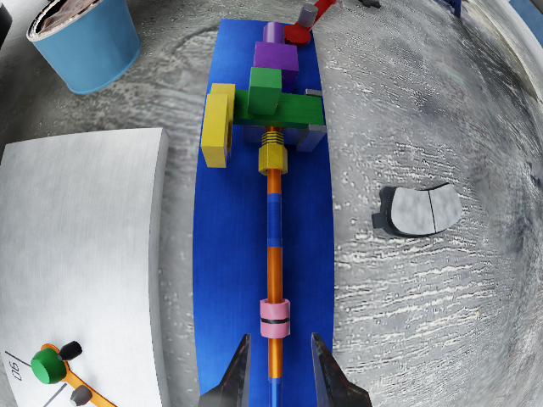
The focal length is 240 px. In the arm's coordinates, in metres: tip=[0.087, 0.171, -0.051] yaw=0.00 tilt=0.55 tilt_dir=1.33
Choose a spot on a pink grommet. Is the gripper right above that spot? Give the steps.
Pink grommet: pixel (272, 320)
Spot straight below the gripper: (270, 316)
Offset right in the picture ~ 0.001 m
Offset up in the picture ~ -0.002 m
Picture right, in the arm's axes = (cos(yaw), sin(yaw)) = (cos(0.00), sin(0.00)) = (1.000, 0.000)
Picture up, in the arm's axes = (-sin(yaw), cos(yaw)) = (0.000, 1.000)
Move = offset right * picture right + offset up * picture up = 0.001 * (1.000, 0.000) + (-0.002) * (0.000, 1.000) = (0.001, -0.002) m
Target = tip + move = (0.087, 0.171) + (0.001, -0.002) = (0.088, 0.169) m
Length of the move = sqrt(0.001**2 + (-0.002)**2) = 0.002 m
Lined up (within 0.02 m)? 0.002 < 0.02, so yes
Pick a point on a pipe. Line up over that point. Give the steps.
Pipe: pixel (277, 295)
Spot straight below the gripper: (270, 316)
Offset right in the picture ~ 0.004 m
Offset up in the picture ~ 0.011 m
Picture right, in the arm's axes = (cos(yaw), sin(yaw)) = (cos(0.00), sin(0.00)) = (1.000, 0.000)
Picture up, in the arm's axes = (-sin(yaw), cos(yaw)) = (0.000, 1.000)
Move = offset right * picture right + offset up * picture up = 0.004 * (1.000, 0.000) + 0.011 * (0.000, 1.000) = (0.004, 0.011) m
Target = tip + move = (0.087, 0.171) + (0.004, 0.011) = (0.091, 0.182) m
Length of the move = sqrt(0.004**2 + 0.011**2) = 0.012 m
Lined up already (within 0.02 m)? 0.012 < 0.02, so yes
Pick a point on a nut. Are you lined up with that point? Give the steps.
Nut: pixel (275, 159)
Spot straight below the gripper: (270, 316)
Offset right in the picture ~ 0.003 m
Offset up in the picture ~ 0.086 m
Picture right, in the arm's axes = (cos(yaw), sin(yaw)) = (cos(0.00), sin(0.00)) = (1.000, 0.000)
Picture up, in the arm's axes = (-sin(yaw), cos(yaw)) = (0.000, 1.000)
Move = offset right * picture right + offset up * picture up = 0.003 * (1.000, 0.000) + 0.086 * (0.000, 1.000) = (0.003, 0.086) m
Target = tip + move = (0.087, 0.171) + (0.003, 0.086) = (0.090, 0.257) m
Length of the move = sqrt(0.003**2 + 0.086**2) = 0.086 m
Lined up (within 0.02 m)? 0.086 >= 0.02, so no
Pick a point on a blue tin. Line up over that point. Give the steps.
Blue tin: pixel (71, 43)
Spot straight below the gripper: (270, 316)
Offset right in the picture ~ -0.165 m
Offset up in the picture ~ 0.186 m
Picture right, in the arm's axes = (cos(yaw), sin(yaw)) = (cos(0.00), sin(0.00)) = (1.000, 0.000)
Picture up, in the arm's axes = (-sin(yaw), cos(yaw)) = (0.000, 1.000)
Move = offset right * picture right + offset up * picture up = -0.165 * (1.000, 0.000) + 0.186 * (0.000, 1.000) = (-0.165, 0.186) m
Target = tip + move = (0.087, 0.171) + (-0.165, 0.186) = (-0.078, 0.357) m
Length of the move = sqrt((-0.165)**2 + 0.186**2) = 0.249 m
Lined up already (within 0.02 m)? 0.249 >= 0.02, so no
